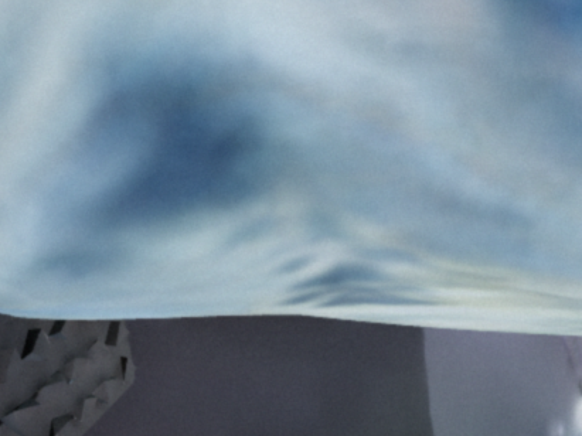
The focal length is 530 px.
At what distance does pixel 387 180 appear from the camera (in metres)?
0.033

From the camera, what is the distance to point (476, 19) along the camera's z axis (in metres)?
0.025

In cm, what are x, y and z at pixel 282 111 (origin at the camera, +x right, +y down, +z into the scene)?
(0.0, -0.5, 2.8)

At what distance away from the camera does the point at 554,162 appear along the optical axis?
0.097 feet

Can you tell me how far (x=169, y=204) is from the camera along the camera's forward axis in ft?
0.120

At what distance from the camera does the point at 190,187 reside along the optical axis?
0.035 metres

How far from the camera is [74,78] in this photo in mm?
28

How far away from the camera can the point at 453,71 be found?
26 mm

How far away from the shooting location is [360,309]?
2.52 inches

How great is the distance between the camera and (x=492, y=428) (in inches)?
7.39

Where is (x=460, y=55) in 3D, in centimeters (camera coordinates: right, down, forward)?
(0.9, -0.8, 2.6)
